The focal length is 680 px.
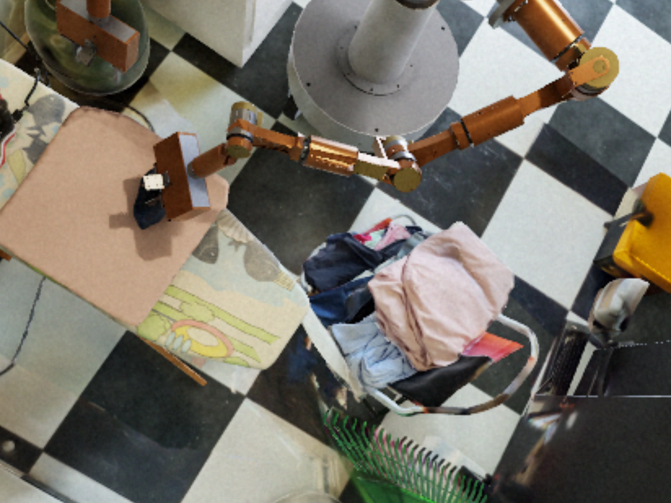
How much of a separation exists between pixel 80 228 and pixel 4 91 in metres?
0.34

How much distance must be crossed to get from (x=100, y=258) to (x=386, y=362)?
0.75 m

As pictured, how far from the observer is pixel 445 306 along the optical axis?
179.2cm

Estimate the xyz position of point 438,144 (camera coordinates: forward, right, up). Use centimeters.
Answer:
(136.6, 21.1, 21.9)

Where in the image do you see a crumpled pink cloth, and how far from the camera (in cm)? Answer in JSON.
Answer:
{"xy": [442, 269], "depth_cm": 183.8}

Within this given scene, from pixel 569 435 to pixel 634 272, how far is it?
0.74 m

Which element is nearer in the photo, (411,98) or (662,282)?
(411,98)

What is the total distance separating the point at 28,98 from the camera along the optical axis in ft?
4.82

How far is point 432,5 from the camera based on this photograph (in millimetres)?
1711

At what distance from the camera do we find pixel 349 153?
1.29m

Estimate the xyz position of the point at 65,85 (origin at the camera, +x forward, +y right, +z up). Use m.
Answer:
(2.247, -0.859, 0.533)

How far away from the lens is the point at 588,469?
175.5 centimetres

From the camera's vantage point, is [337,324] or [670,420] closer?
[670,420]

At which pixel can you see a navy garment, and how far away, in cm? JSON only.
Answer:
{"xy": [346, 248], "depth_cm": 198.5}

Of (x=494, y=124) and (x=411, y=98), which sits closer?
(x=494, y=124)

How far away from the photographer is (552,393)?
2.29 metres

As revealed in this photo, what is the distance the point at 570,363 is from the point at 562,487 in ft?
1.86

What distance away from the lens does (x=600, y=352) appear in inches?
93.07

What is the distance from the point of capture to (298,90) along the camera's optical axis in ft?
6.91
